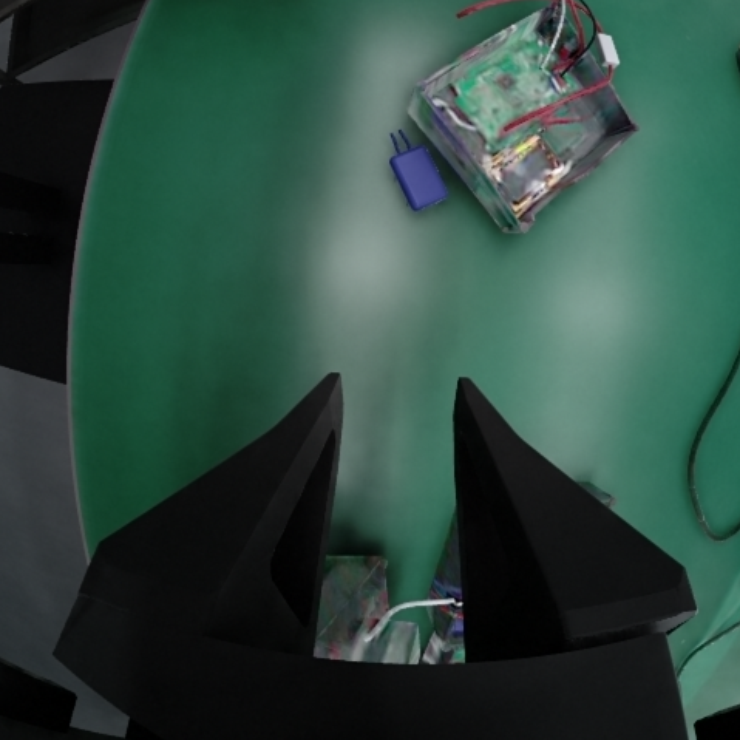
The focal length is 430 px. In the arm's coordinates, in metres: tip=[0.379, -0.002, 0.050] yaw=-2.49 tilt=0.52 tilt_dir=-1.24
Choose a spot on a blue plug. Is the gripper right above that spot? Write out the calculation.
Blue plug: at (420, 176)
Spot straight below the gripper: (370, 344)
Offset right in the picture: about 0.019 m
Offset up in the picture: about 0.075 m
Picture right, in the arm's axes = (cos(yaw), sin(yaw)) = (cos(-2.49), sin(-2.49)) = (-0.795, -0.606)
Picture up, in the arm's axes = (-sin(yaw), cos(yaw)) = (0.606, -0.795)
Move = offset right * picture right + offset up * picture up = 0.019 * (-0.795, -0.606) + 0.075 * (0.606, -0.795) = (0.030, -0.071) m
Goal = tip + move = (0.379, -0.002) + (0.030, -0.071) = (0.409, -0.073) m
Distance to move = sqrt(0.030^2 + (-0.071)^2) = 0.077 m
Lined up (within 0.02 m)? 0.077 >= 0.02, so no
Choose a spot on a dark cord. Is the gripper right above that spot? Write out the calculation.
Dark cord: at (691, 470)
Spot straight below the gripper: (370, 344)
Offset right in the picture: about 0.215 m
Offset up in the picture: about -0.090 m
Picture right, in the arm's axes = (cos(yaw), sin(yaw)) = (cos(-2.49), sin(-2.49)) = (-0.795, -0.606)
Picture up, in the arm's axes = (-sin(yaw), cos(yaw)) = (0.606, -0.795)
Move = offset right * picture right + offset up * picture up = 0.215 * (-0.795, -0.606) + (-0.090) * (0.606, -0.795) = (-0.225, -0.059) m
Goal = tip + move = (0.379, -0.002) + (-0.225, -0.059) = (0.154, -0.061) m
Distance to move = sqrt((-0.225)^2 + (-0.059)^2) = 0.233 m
Lined up (within 0.02 m)? 0.233 >= 0.02, so no
